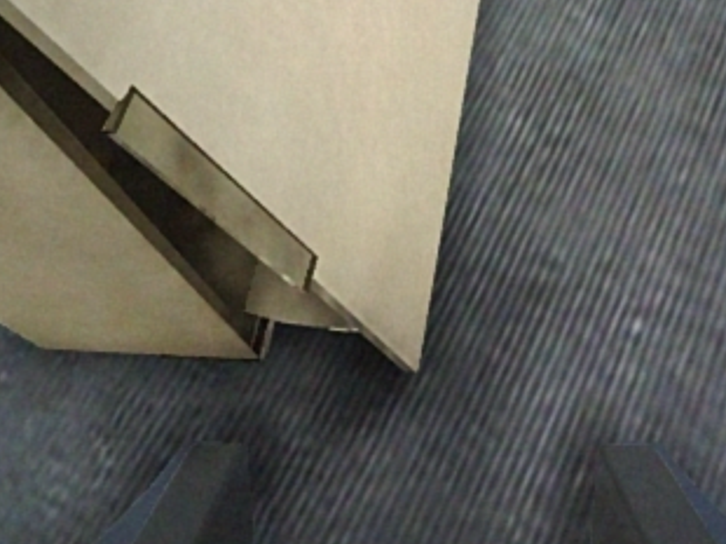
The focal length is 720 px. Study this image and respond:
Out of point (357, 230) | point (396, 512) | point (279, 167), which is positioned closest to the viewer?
point (279, 167)

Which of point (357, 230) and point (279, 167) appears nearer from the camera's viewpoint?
point (279, 167)

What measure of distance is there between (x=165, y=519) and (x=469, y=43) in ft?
0.448

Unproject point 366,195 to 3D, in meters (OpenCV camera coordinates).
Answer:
(0.001, -0.014, 0.130)

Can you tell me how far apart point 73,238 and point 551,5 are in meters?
0.154

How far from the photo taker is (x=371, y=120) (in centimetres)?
13.1

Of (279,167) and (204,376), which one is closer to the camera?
(279,167)

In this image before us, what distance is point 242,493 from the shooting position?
4.96 inches

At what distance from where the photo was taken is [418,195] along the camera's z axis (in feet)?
0.505

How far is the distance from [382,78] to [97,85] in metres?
0.072

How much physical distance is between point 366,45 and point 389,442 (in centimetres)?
8.4

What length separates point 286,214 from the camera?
10.4 centimetres

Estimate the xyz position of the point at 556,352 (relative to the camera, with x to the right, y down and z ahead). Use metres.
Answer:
(0.045, 0.019, 0.165)

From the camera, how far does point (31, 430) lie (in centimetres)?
16.8

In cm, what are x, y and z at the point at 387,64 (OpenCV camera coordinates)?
(0.5, -4.0, 13.8)

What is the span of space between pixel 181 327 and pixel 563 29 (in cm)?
13.4

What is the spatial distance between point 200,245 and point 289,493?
6.2 cm

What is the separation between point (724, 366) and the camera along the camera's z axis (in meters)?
0.160

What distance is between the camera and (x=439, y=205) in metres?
0.167

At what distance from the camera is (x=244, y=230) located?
0.310ft

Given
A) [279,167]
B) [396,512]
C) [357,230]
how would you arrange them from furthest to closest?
[396,512] > [357,230] > [279,167]

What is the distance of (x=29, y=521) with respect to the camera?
16.0 cm
